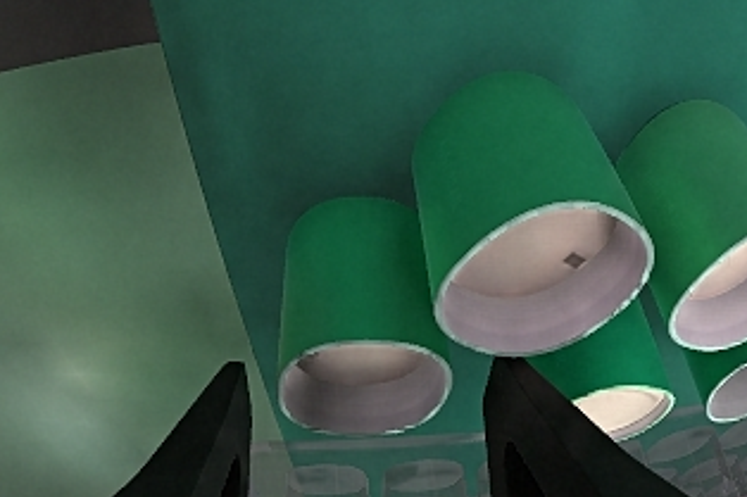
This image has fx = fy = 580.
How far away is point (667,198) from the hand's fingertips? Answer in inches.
About 2 in.

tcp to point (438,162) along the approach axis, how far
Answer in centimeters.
1 cm more.

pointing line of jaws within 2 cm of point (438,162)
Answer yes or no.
No

